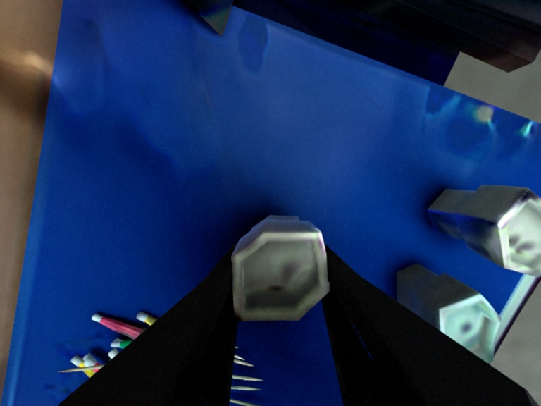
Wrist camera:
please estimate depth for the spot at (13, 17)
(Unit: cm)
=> 12.1
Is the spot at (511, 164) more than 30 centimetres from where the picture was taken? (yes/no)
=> no
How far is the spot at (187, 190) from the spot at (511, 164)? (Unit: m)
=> 0.249
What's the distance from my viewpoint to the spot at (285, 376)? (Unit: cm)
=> 18.8
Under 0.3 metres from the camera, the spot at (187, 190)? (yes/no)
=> yes
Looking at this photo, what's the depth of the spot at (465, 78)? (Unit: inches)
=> 32.9
